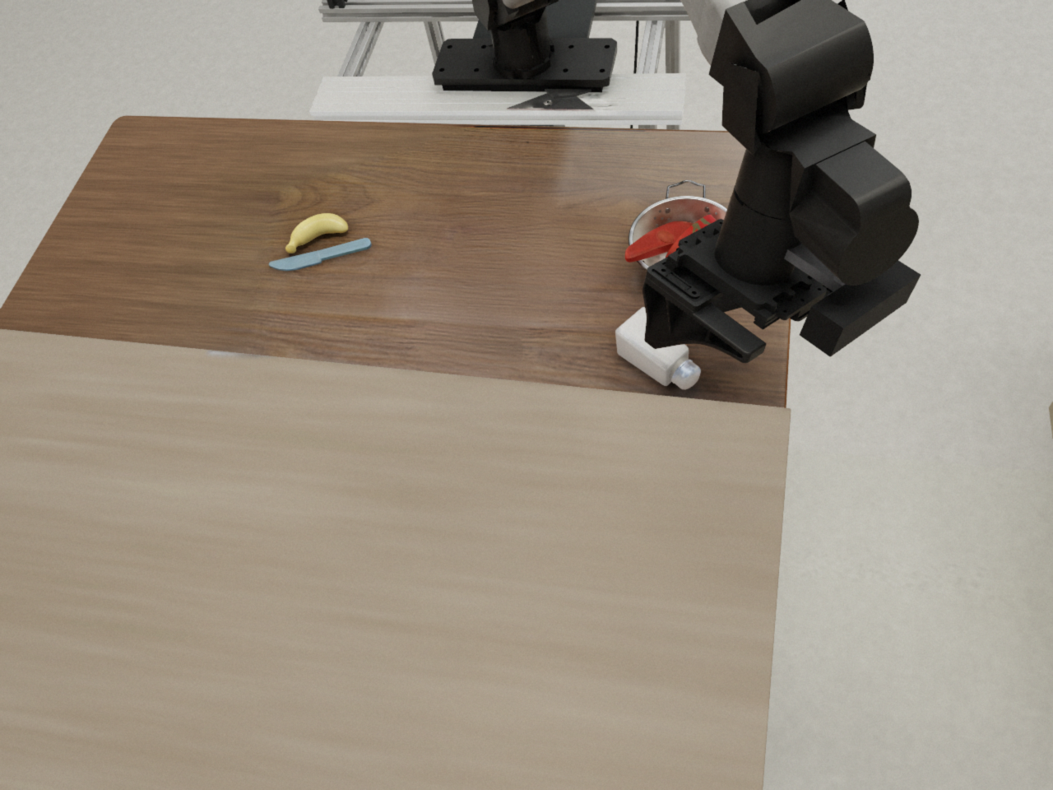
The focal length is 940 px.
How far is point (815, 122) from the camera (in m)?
0.570
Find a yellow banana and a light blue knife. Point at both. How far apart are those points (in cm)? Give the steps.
Yellow banana: pixel (305, 232), depth ~ 94.0 cm
Light blue knife: pixel (365, 243), depth ~ 93.8 cm
Difference across the image ~ 6.1 cm
Depth difference = 94.0 - 93.8 = 0.2 cm
Distance = sqrt(difference across the image**2 + depth difference**2) = sqrt(6.1**2 + 0.2**2) = 6.1 cm
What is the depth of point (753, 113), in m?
0.551
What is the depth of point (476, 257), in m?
0.914
